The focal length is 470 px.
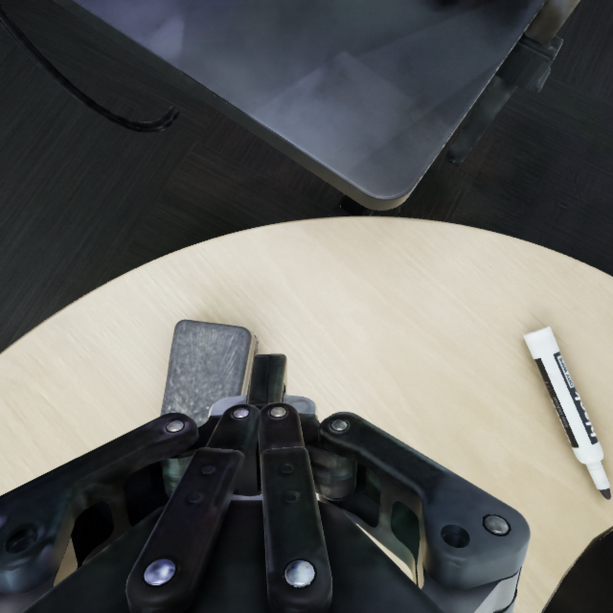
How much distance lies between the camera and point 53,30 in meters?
1.132

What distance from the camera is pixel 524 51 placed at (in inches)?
13.55

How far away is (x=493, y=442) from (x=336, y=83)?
25.6cm

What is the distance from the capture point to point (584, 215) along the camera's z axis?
3.644 ft

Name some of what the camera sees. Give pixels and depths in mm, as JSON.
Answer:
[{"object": "white marker", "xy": [583, 449], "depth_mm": 310}]

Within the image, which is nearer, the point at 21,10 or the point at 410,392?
the point at 410,392

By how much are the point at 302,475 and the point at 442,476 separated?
0.034 meters

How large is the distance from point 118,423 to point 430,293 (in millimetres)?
234

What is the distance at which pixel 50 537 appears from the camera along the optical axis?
0.321 ft

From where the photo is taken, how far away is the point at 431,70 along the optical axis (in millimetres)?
286

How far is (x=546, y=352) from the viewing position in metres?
0.320

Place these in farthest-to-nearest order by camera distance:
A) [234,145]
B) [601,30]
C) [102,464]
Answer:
1. [601,30]
2. [234,145]
3. [102,464]

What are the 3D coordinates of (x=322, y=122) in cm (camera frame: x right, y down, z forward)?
(0.9, -10.8, 27.5)

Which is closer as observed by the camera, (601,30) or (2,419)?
(2,419)

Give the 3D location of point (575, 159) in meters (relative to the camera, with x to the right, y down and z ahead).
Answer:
(0.655, -0.359, 1.141)

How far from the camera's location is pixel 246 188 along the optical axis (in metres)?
1.075

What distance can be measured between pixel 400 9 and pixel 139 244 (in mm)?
854

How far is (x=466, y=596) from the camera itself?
94mm
